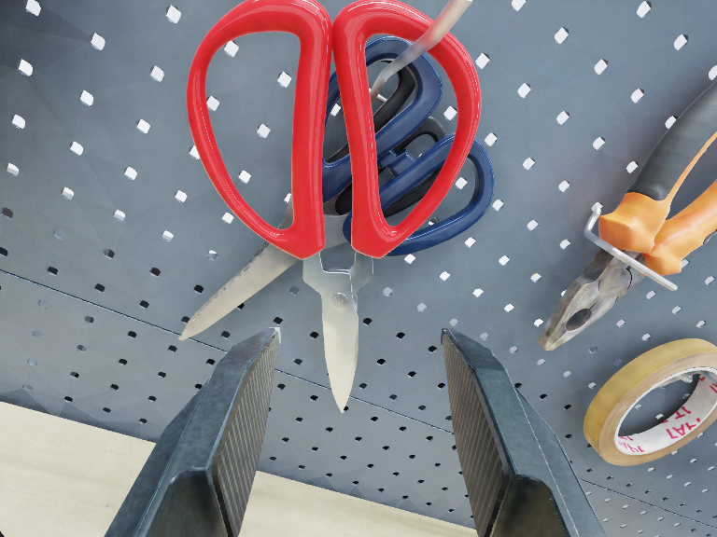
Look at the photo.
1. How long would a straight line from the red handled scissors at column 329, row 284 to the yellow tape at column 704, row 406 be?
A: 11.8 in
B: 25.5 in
A
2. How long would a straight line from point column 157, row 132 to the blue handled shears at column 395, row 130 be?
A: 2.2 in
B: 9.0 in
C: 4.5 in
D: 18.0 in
C
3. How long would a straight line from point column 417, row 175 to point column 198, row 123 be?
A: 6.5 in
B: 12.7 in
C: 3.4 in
C
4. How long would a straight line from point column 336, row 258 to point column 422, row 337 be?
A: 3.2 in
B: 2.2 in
A
